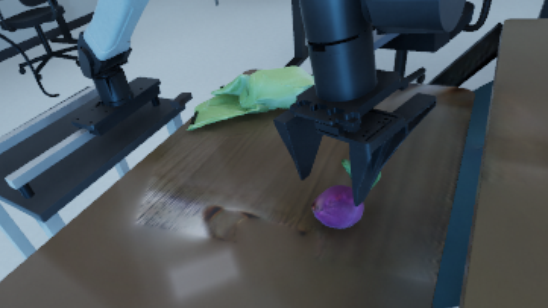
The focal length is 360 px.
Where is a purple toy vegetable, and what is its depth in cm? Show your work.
Position in the image: (333, 199)
Endpoints: (323, 192), (355, 224)
Span in the image = sqrt((355 - 323)^2 + (224 - 192)^2) = 45 px
Actual span: about 4.7 cm
Depth = focal length * actual span / span in the image = 360 * 4.7 / 45 = 37.6 cm
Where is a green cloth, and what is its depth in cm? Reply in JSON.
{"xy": [249, 99], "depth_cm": 63.3}
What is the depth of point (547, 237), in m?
0.240
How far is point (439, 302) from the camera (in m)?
1.041
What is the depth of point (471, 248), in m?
0.244
